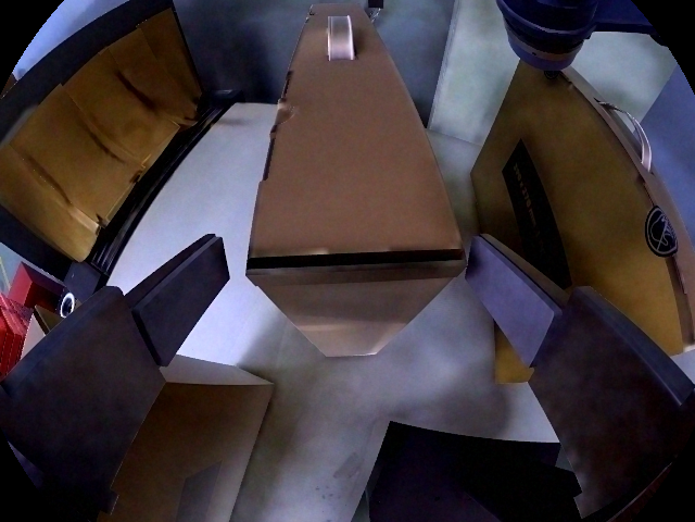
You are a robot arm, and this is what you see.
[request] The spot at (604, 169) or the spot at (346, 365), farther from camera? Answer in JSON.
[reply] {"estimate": "spot at (346, 365)"}
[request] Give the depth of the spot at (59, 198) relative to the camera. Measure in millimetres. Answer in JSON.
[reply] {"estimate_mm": 310}
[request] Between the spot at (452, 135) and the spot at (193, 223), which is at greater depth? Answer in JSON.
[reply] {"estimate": "spot at (452, 135)"}
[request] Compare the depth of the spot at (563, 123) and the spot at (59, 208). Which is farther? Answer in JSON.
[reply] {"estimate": "spot at (59, 208)"}
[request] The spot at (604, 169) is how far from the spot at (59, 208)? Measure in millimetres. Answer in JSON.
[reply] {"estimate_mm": 866}
